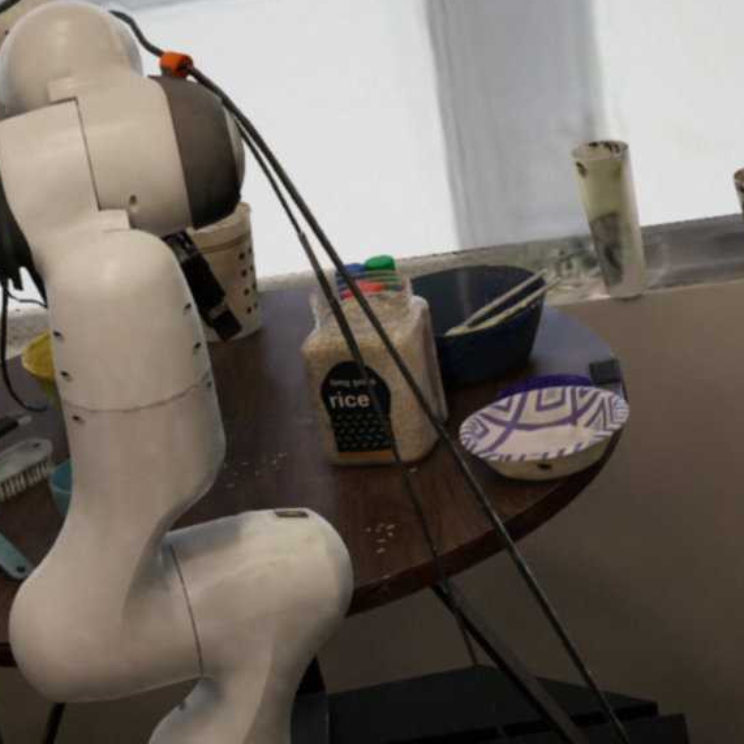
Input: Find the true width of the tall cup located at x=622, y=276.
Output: I'd say 0.06 m.
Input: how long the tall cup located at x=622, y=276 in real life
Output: It measures roughly 0.18 m.
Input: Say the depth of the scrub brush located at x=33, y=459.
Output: The scrub brush located at x=33, y=459 sits about 3.13 m away.
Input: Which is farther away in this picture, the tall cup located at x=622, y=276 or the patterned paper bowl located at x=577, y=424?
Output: The tall cup is farther.
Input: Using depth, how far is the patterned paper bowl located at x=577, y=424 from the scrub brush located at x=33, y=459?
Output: Straight line: 0.51 m.
